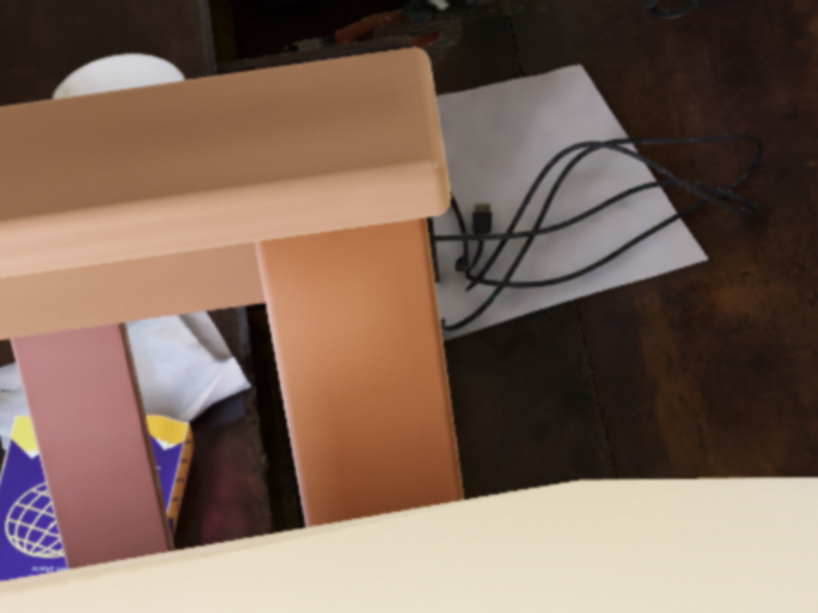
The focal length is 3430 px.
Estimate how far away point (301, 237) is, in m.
1.05
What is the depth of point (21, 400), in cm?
208.8
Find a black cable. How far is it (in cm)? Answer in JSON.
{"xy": [485, 229], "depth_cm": 254.4}
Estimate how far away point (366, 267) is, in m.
1.05
